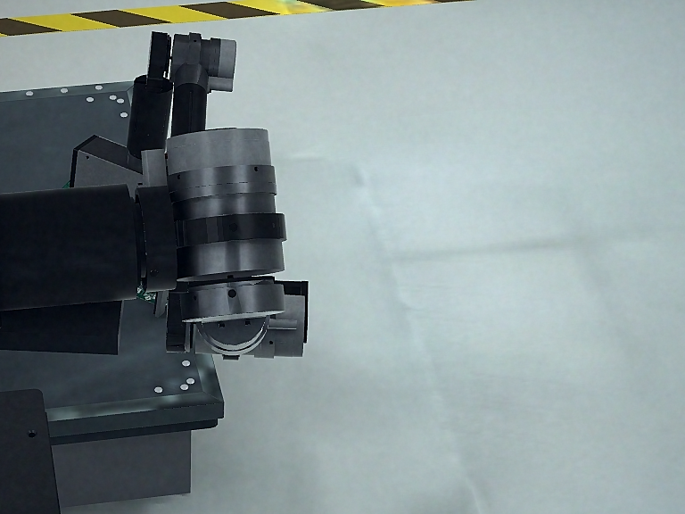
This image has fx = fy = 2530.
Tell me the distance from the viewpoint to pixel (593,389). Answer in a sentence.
The picture puts pixel (593,389) at a depth of 2.98 m.
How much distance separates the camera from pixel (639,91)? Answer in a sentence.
From where the picture was taken, pixel (639,91) is about 3.42 m away.
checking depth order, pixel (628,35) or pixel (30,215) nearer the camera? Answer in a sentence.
Between pixel (628,35) and pixel (30,215), the one that comes first in depth is pixel (30,215).
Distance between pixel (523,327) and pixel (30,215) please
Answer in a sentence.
Pixel (523,327) and pixel (30,215) are 1.17 m apart.
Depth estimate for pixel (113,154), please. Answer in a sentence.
Along the camera's viewing axis, pixel (113,154) is 2.73 m out.
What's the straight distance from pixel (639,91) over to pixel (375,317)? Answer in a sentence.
The Euclidean distance from pixel (639,91) to pixel (375,317) measures 0.59 m.
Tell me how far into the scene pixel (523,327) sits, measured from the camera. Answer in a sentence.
The distance from the camera to pixel (523,327) comes out to 3.05 m.
